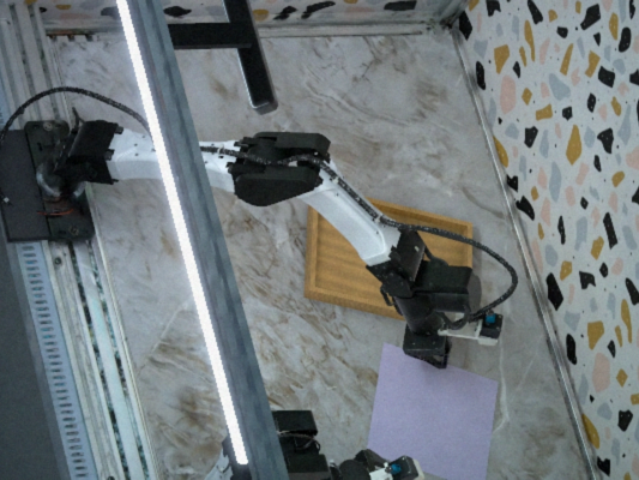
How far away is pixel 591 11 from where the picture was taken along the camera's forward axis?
4432 mm

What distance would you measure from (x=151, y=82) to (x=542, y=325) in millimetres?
1409

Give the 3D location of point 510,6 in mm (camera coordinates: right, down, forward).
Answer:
(307, -376, 4641)

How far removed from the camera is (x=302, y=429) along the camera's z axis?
149.36 inches

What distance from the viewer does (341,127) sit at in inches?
180.02

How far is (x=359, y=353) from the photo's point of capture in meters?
4.383

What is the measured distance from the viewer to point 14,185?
14.015 ft

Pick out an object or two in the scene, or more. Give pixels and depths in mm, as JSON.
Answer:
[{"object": "wooden tray", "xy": [435, 219], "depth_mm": 4530}]

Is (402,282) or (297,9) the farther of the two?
(297,9)

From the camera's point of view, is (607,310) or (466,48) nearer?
(607,310)

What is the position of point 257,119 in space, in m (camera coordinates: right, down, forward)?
(-0.098, -0.189, 4.517)

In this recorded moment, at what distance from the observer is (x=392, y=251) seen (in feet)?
13.682

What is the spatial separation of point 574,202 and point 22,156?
873 millimetres

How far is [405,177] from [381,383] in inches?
14.98

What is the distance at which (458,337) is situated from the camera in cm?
446.8

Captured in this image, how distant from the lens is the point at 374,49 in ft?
15.333

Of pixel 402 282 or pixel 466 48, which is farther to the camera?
pixel 466 48

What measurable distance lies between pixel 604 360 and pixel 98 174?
0.856m
